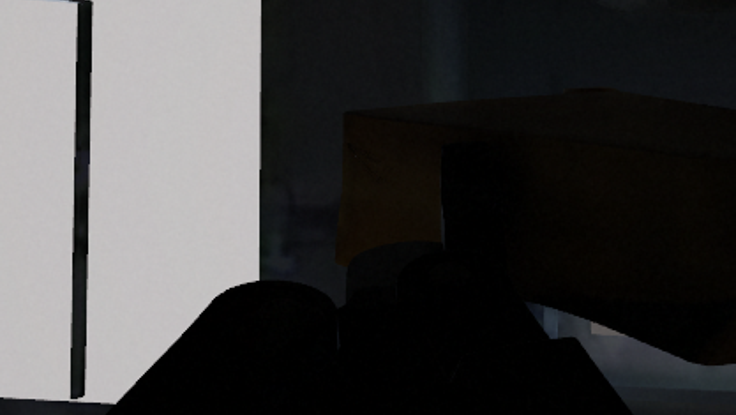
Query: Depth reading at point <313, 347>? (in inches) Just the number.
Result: 4.6
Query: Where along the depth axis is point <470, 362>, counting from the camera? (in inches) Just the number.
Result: 4.1
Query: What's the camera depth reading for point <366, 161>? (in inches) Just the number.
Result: 7.9
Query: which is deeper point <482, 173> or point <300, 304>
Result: point <482, 173>
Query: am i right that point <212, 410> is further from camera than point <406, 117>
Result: Nope
